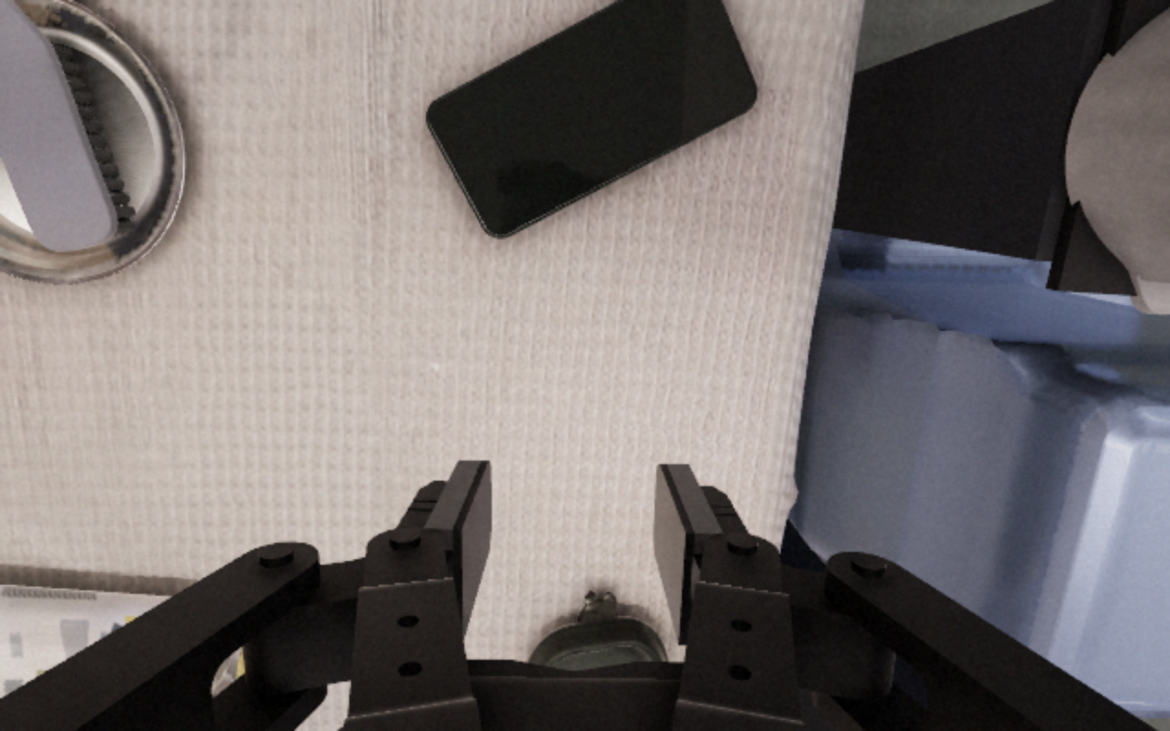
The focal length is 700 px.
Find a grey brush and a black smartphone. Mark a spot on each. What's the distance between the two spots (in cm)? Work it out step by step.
Grey brush: pixel (72, 180), depth ≈ 32.2 cm
Black smartphone: pixel (640, 106), depth ≈ 34.9 cm
Offset in the image plane ≈ 26.9 cm
Depth offset = 34.9 - 32.2 = 2.7 cm
Straight-line distance = √(offset in the image plane² + depth offset²) = √(26.9² + 2.7²) = 27.0 cm
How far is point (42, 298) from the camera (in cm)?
36.9
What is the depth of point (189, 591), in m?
0.10
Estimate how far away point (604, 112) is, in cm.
34.9
